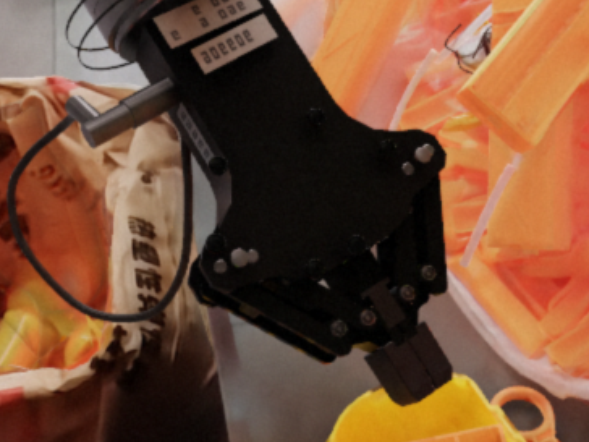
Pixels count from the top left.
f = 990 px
Q1. Quick one: depth of pixel (578, 347), in cm? Roughly is fine. Format: JSON
A1. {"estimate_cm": 38}

Q2. Pixel (279, 224) is how far from the camera, in cm? Roughly is fine. Format: JSON
A2. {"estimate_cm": 30}

Q3. is pixel (186, 245) behind pixel (190, 360) depth-wise
Format: JSON
A3. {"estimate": false}

Q4. Report the depth value at pixel (49, 153). Give it in cm. Roughly is fine. Format: JSON
A4. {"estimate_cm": 89}

